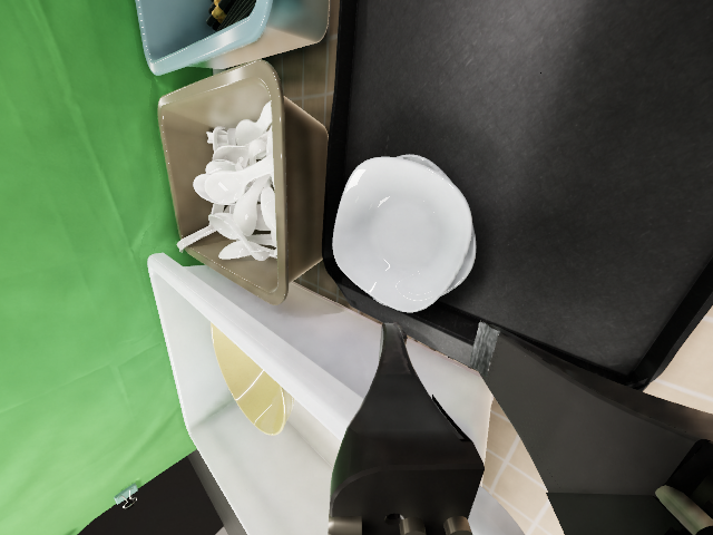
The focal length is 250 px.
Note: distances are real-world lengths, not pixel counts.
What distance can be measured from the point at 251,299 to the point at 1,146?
12.52 inches

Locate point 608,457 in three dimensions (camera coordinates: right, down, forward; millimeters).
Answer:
(62, 47, 60)

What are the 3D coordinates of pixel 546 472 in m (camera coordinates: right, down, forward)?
(0.060, 0.065, 0.078)

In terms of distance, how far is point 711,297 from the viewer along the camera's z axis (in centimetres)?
13.2

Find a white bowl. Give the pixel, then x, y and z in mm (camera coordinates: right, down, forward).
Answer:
[396, 240], at (38, -26, 243)

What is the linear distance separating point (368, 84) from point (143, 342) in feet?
1.747

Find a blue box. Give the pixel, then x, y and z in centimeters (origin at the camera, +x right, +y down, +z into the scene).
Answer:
(173, 23), at (-25.1, -33.2, 34.0)

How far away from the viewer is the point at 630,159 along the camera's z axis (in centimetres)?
14.7

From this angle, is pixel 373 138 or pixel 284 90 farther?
pixel 284 90

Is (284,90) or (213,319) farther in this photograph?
(284,90)

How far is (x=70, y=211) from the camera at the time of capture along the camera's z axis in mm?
326

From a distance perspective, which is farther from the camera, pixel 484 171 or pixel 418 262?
pixel 418 262

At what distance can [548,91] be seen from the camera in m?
0.163

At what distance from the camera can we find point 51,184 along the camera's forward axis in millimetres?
308

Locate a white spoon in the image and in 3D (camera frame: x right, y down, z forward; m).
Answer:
(223, 227), at (-0.215, -0.063, 0.396)

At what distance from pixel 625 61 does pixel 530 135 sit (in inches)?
1.95

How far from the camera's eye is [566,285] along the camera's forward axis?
17.8cm

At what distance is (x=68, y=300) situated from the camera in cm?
34.6

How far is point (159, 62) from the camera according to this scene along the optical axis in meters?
0.316

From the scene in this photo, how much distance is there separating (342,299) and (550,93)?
27.3cm
